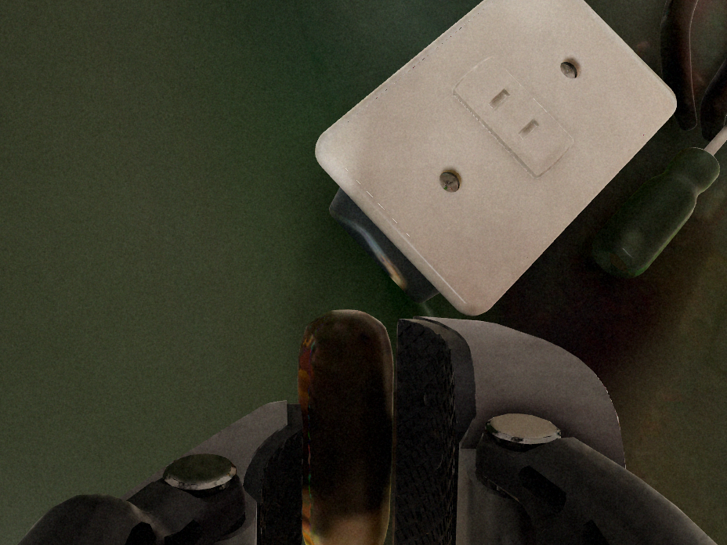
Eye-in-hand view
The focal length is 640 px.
What vertical jog, in the gripper frame, puts the fingertips in line with the single socket plate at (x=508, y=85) (cm)? Answer: 7.5 centimeters up in the tool frame.
Tell me how far the end effector's fingertips are from the green handled screwdriver at (x=631, y=247). Measure in cm. Answer: The gap is 16.5 centimeters.
Tell me the sideways offset of the single socket plate relative to the end effector. Measure in cm. Answer: Something like 5.6 centimeters to the right.
By how much should the gripper move forward to bring its tips level with the single socket plate (cm)? Answer: 9.9 centimeters along the approach axis.
